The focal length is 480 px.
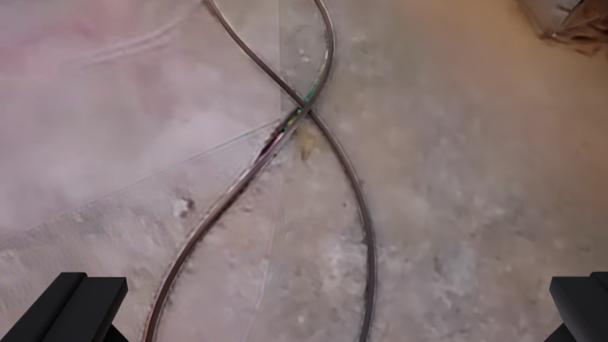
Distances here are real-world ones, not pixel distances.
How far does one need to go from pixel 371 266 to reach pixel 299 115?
333 millimetres

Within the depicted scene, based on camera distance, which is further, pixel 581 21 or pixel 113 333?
pixel 581 21

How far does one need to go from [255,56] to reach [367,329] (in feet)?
1.98

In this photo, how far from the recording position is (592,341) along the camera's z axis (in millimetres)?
76

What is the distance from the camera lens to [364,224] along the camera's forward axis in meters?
0.91

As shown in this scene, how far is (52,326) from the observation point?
0.08 metres

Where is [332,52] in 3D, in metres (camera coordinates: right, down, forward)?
(0.062, -0.256, 1.046)

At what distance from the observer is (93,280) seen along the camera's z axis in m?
0.09

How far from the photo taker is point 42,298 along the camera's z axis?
8.0 centimetres

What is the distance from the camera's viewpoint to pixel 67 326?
0.08 meters

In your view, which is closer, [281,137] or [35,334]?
[35,334]

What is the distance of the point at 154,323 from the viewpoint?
0.85 meters

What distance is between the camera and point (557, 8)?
1018mm

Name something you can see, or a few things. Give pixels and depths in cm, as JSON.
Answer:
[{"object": "dark cord", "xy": [252, 54], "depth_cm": 104.5}]

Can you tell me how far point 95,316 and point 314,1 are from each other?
1108 millimetres

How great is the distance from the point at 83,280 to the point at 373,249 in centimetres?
83.4

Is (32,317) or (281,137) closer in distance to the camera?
(32,317)

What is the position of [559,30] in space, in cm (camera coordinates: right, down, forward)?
(55.5, -30.4, 105.4)
